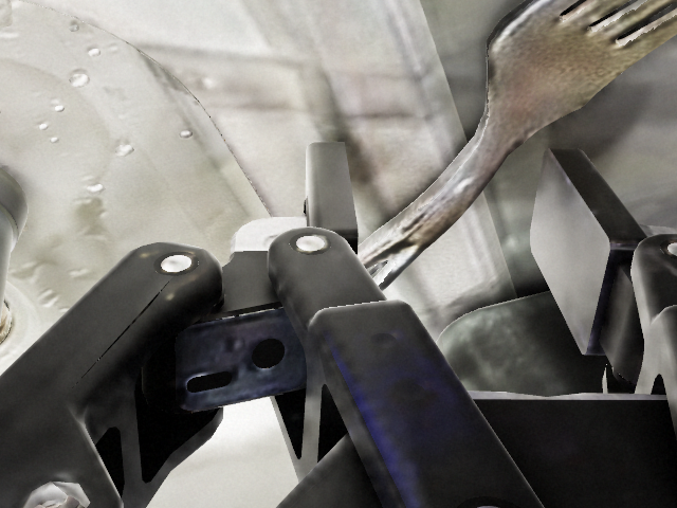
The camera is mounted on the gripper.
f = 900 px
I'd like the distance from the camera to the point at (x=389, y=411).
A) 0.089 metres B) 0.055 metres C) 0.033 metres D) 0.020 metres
A)
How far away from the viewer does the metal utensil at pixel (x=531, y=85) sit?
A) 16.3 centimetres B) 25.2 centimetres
A)
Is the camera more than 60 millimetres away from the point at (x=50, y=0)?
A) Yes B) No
A)
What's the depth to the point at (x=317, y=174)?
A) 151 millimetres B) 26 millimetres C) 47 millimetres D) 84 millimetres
A)
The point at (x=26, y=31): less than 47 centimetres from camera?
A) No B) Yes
B)
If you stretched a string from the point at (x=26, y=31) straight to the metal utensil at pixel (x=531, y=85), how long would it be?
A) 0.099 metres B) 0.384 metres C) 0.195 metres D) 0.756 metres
C)
